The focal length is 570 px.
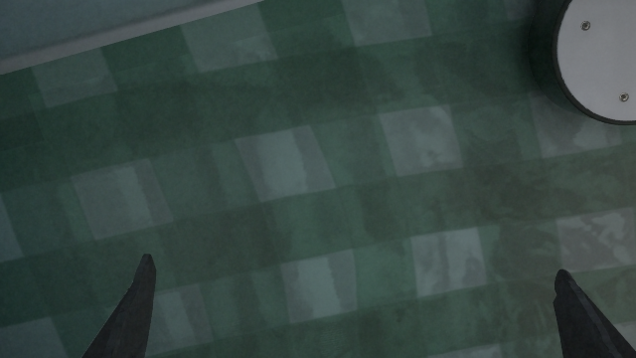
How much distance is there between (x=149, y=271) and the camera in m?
0.107

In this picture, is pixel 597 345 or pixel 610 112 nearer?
pixel 597 345

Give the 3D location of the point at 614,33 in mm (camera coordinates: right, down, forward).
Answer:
(108, -53, 206)

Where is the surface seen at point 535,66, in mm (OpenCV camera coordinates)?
(87, -45, 227)

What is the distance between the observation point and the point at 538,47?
0.220 m

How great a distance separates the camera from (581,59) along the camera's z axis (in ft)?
0.682

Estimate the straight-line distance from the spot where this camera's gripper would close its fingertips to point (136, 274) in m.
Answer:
0.040

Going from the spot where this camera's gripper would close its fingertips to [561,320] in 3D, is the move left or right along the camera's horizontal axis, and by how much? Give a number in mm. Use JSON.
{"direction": "right", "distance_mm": 38}

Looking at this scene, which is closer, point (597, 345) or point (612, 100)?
point (597, 345)

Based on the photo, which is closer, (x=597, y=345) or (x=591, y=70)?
(x=597, y=345)

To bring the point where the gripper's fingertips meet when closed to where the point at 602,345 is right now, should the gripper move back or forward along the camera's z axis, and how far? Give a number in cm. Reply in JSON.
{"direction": "back", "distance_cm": 2.5}

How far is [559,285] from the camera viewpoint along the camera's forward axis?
0.104 metres

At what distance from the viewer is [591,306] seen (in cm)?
9.4

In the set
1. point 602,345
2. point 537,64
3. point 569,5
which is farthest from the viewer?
point 537,64

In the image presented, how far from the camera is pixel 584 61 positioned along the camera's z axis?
8.19 inches

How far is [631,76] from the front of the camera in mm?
209

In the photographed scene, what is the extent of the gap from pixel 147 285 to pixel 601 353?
78 millimetres

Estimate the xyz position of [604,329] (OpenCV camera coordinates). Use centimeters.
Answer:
(4.5, 2.4, 9.0)

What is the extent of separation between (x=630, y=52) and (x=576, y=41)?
0.020 meters

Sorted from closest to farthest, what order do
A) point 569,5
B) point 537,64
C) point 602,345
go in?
point 602,345
point 569,5
point 537,64

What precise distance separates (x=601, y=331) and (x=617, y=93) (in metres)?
0.149

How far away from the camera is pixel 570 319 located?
9.9cm

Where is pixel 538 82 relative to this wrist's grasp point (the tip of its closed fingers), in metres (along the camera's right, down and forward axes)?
(0.084, -0.055, 0.119)

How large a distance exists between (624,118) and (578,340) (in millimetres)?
146

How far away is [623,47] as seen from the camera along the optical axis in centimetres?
20.7
